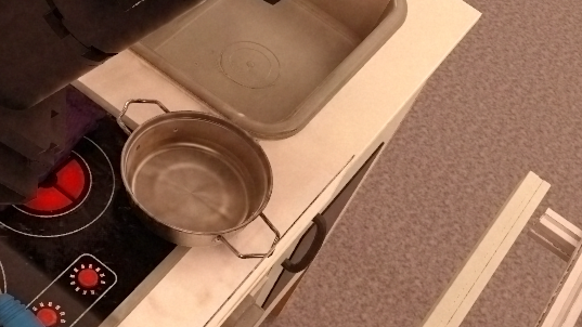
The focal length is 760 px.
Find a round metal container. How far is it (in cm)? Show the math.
Position in the image: (209, 204)
Edge pixels: (120, 160), (269, 197)
Size in the image = √((269 − 120)² + (197 − 160)²) = 154 px
True size ≈ 10.1 cm
Depth = focal length × true size / size in the image = 760 × 10.1 / 154 = 49.8 cm
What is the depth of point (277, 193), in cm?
54.4
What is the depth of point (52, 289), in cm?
46.7
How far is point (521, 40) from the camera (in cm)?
170.4
